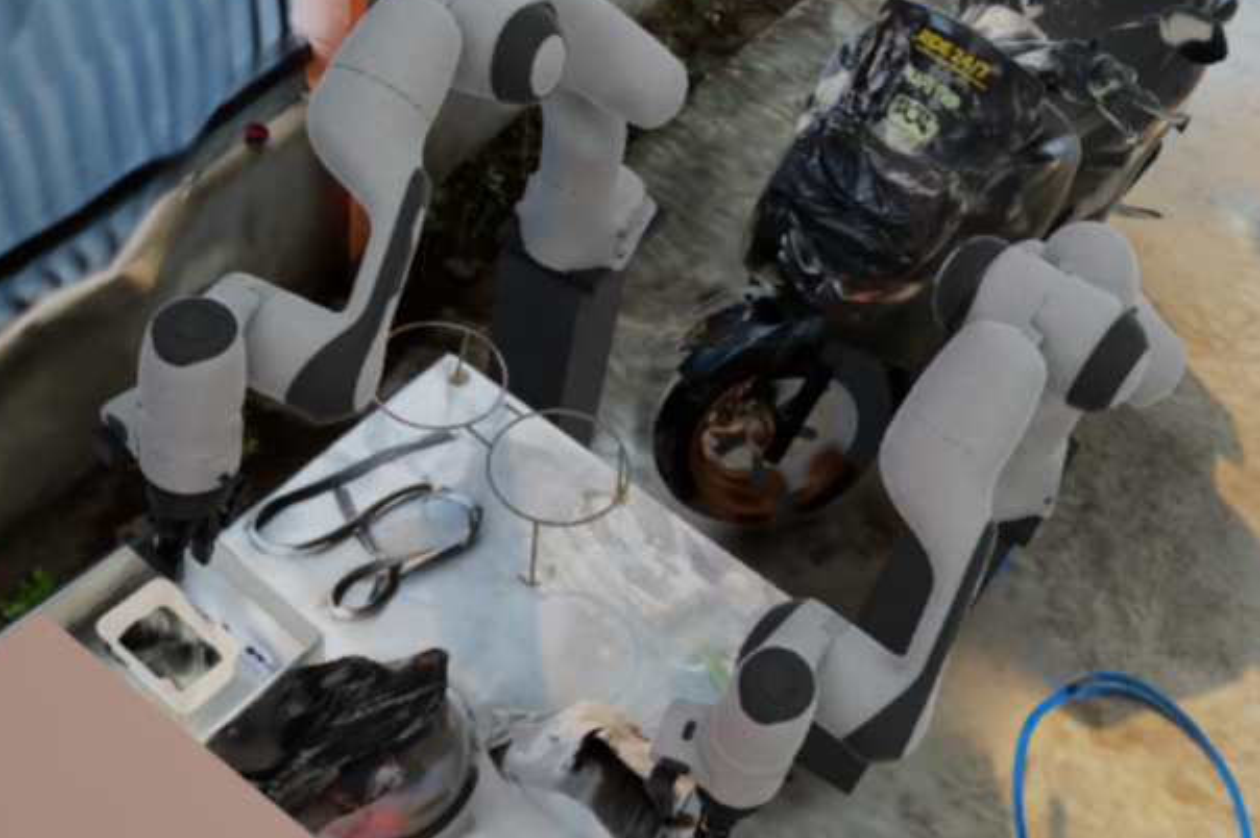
the white plastic tub actual length:
0.14 m
breadth of the black plastic bag seen at [818, 203]:
0.29 m
distance camera to the coiled belts:
1.59 m
